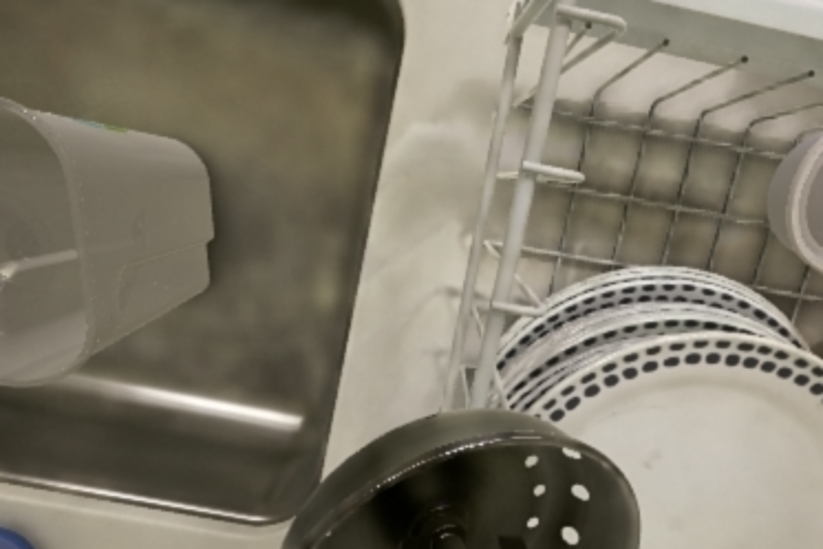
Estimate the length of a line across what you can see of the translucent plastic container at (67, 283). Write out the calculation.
Physical size ≈ 14.0 cm
Opposite edges: (35, 110), (92, 354)
Size in the image = √((92 - 35)² + (354 - 110)²) = 251 px
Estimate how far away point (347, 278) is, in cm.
49.5
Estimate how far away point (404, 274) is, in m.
0.36
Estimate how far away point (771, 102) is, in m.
0.34
